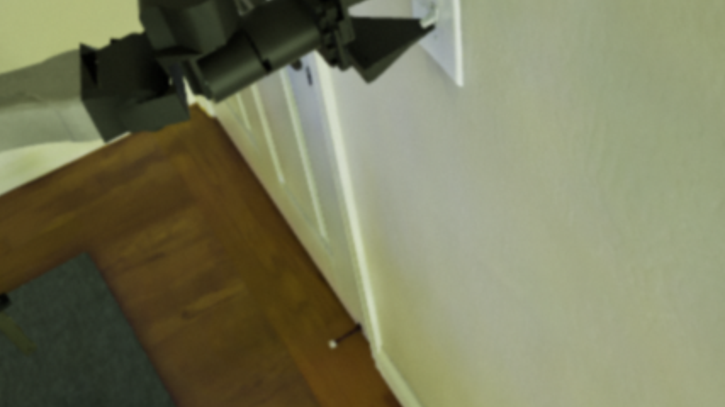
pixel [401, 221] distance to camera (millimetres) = 1349
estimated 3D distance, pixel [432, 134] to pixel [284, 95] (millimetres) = 644
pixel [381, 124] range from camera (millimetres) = 1202
